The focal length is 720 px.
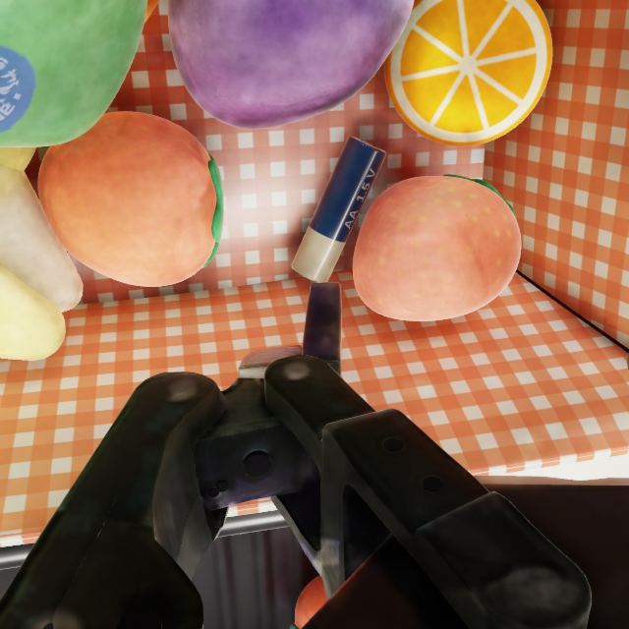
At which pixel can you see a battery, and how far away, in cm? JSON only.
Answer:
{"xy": [353, 194], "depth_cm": 23.9}

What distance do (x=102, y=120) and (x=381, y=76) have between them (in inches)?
3.81

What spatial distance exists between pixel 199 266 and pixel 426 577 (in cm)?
14.6

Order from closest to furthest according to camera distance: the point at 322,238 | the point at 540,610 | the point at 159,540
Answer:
1. the point at 540,610
2. the point at 159,540
3. the point at 322,238

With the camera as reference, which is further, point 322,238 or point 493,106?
point 322,238

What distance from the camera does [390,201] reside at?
0.704ft

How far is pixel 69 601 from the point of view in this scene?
7.5 centimetres

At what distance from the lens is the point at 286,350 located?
0.136 m

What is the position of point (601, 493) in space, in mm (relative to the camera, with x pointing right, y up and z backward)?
(38, -24, -95)

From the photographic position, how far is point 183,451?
0.107 meters

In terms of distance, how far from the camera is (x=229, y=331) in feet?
0.785

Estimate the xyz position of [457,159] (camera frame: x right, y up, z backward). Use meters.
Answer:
(0.052, 0.056, -0.259)

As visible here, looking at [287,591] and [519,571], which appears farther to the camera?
[287,591]

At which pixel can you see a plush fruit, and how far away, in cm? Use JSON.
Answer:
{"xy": [442, 254], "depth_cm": 19.8}

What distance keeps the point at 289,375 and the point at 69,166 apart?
0.336ft

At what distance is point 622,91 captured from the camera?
8.10 inches

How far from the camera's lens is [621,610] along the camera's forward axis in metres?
0.078

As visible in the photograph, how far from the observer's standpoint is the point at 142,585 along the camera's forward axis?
0.079m
